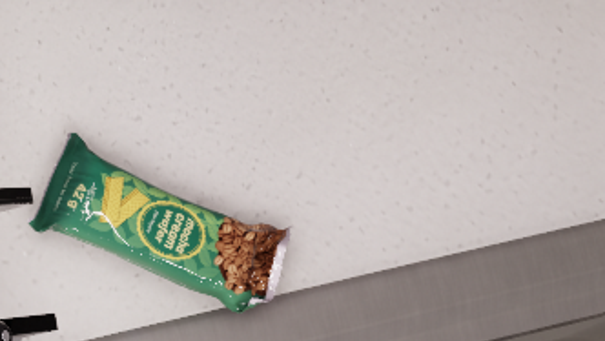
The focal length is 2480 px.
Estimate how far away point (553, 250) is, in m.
1.317
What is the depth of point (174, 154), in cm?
128.8
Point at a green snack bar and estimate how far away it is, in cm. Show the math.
Pixel: (245, 270)
Edges: (49, 179), (278, 279)
Size in the image = √((278 - 49)² + (279 - 179)²) = 250 px
Actual size ≈ 12.8 cm
Depth = focal length × actual size / size in the image = 2480 × 12.8 / 250 = 127.0 cm
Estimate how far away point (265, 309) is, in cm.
128.3
